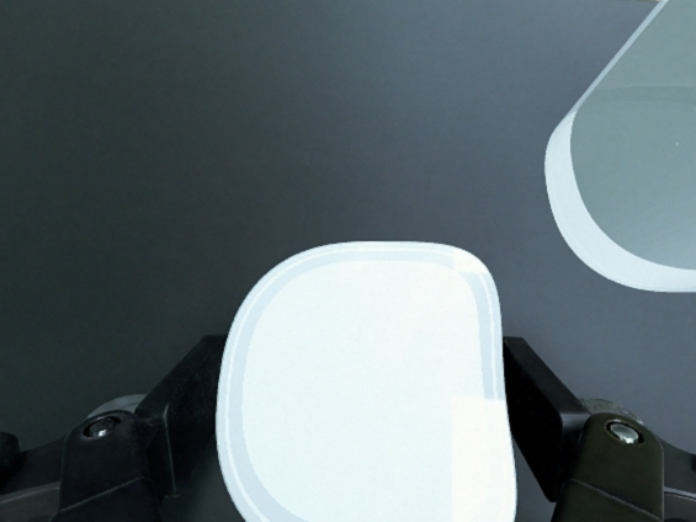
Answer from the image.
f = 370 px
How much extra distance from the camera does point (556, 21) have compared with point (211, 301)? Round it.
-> 1 inch
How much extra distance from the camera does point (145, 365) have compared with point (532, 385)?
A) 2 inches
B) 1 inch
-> A
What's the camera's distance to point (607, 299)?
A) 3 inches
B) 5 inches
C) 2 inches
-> B
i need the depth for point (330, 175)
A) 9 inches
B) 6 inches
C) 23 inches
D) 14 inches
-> B
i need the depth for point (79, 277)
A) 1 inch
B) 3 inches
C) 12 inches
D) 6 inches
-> D
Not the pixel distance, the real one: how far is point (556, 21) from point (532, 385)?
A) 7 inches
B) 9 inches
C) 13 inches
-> A
